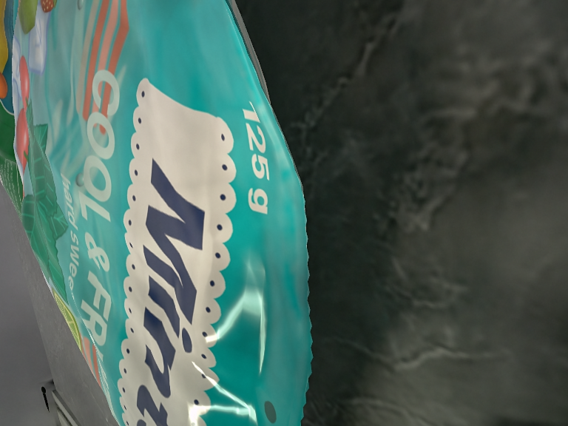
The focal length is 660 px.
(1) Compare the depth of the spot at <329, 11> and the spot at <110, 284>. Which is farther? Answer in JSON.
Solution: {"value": "spot at <110, 284>"}
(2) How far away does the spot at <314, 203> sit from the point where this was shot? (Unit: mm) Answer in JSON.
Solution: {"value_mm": 127}
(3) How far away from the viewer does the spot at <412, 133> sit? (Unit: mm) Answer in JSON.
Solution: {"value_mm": 97}
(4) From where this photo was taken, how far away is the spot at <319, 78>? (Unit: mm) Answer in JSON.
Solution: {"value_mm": 115}
